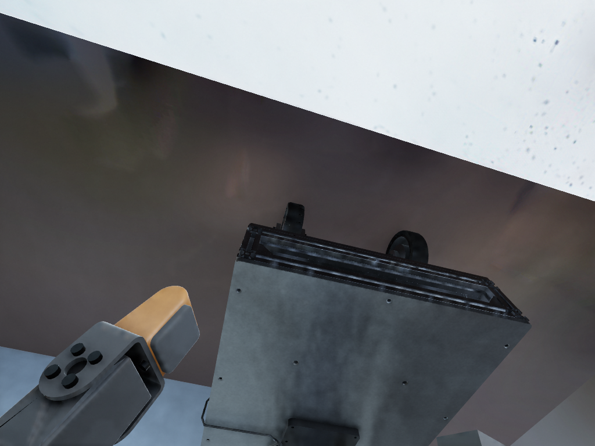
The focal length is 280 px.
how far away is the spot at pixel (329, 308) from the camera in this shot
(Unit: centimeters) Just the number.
48.9
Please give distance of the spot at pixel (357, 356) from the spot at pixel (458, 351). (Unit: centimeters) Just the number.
18.9
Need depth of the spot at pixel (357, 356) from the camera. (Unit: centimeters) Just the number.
54.3
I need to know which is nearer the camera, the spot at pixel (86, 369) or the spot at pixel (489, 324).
spot at pixel (86, 369)
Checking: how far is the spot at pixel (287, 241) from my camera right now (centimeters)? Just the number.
54.1
